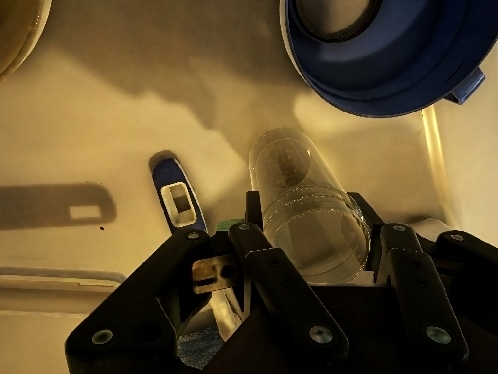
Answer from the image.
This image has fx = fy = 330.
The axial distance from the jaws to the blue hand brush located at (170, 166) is 0.053 m.
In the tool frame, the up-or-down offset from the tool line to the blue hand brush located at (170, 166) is 0.005 m up.
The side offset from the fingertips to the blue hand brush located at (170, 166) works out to 0.077 m to the left.
